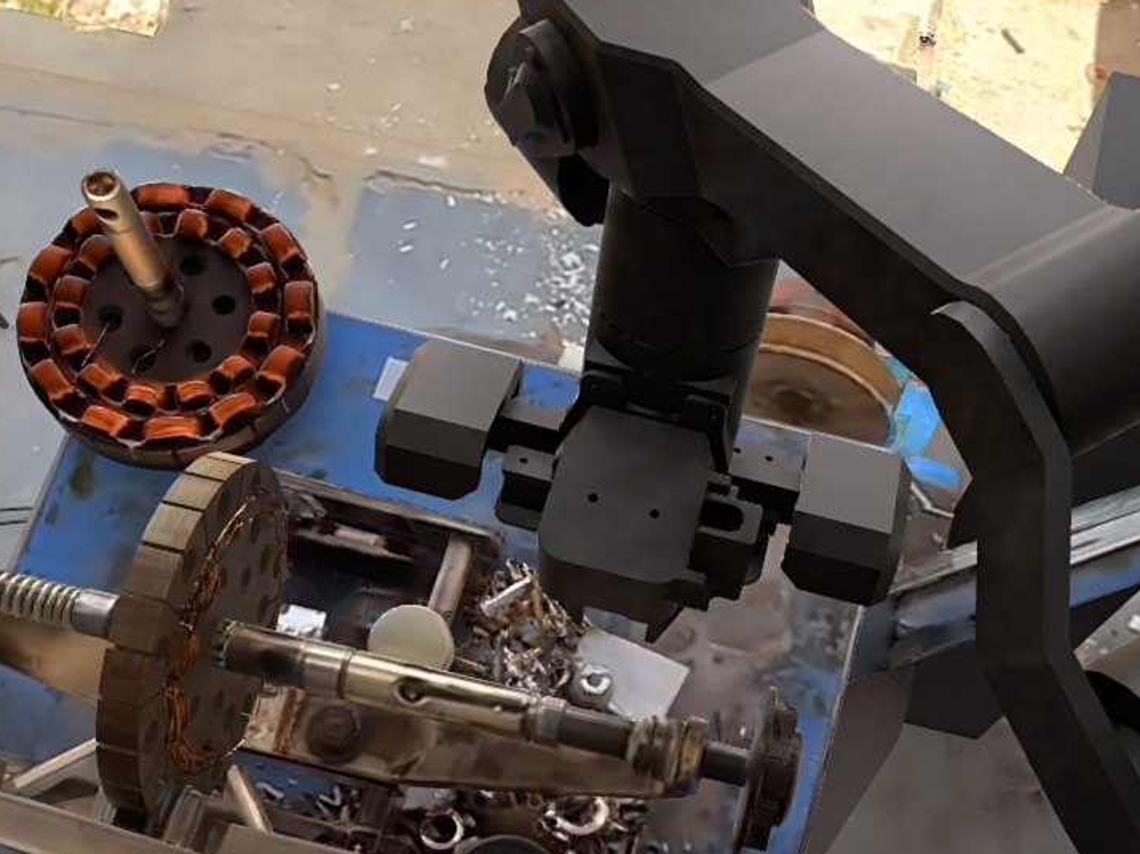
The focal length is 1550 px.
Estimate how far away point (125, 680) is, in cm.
44.9
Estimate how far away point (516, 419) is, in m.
0.548
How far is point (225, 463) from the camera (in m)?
0.488
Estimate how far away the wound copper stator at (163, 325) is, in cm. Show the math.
Actual size ≈ 13.4 cm
Endpoints: (20, 300), (323, 353)
Size in pixels = √((323 − 20)² + (353 − 300)²) = 308 px
Depth = focal length × actual size ÷ size in pixels = 1550 × 13.4 ÷ 308 = 67.4 cm
